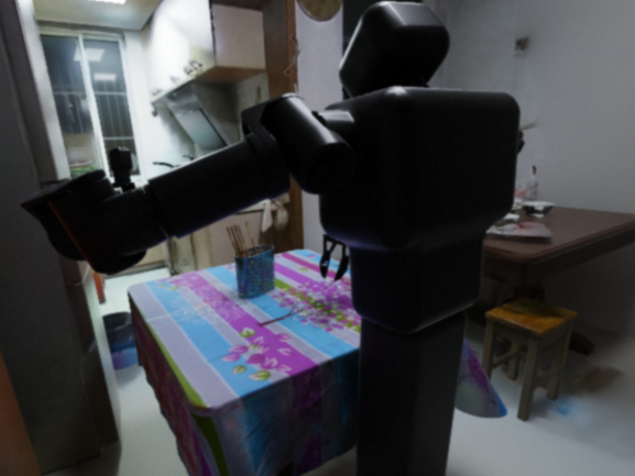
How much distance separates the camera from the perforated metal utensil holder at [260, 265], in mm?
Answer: Somewhere near 1136 mm.
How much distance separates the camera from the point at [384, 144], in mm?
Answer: Somewhere near 509 mm.
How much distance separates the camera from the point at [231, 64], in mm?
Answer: Somewhere near 2320 mm.
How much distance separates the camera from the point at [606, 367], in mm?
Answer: Somewhere near 1966 mm.
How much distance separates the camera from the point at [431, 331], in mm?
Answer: Somewhere near 659 mm.
